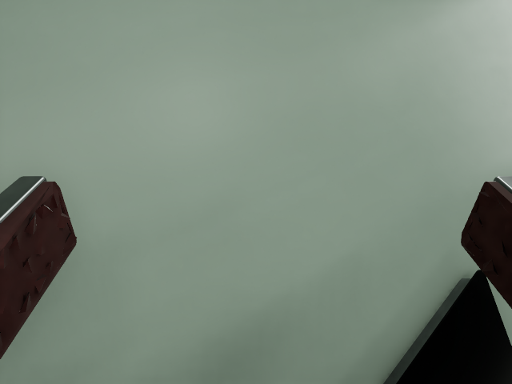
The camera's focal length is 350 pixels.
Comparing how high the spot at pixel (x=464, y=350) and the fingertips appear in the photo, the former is lower.
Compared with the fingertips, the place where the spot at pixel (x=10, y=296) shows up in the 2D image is lower.
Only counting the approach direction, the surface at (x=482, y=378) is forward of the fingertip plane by 4.6cm.
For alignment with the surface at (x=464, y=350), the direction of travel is right.
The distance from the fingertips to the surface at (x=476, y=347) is 18.6cm.
